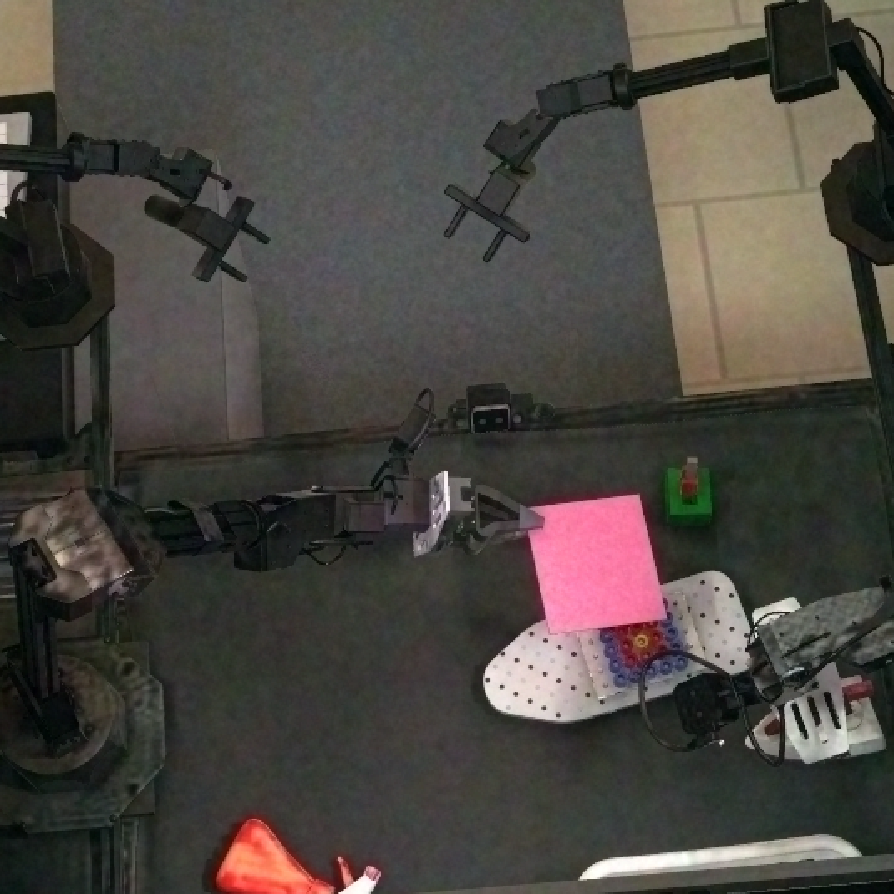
### Is the pink rectangular sheet at [587, 594] small enough across to fit a 0.3 feet opening? Answer in JSON.
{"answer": false}

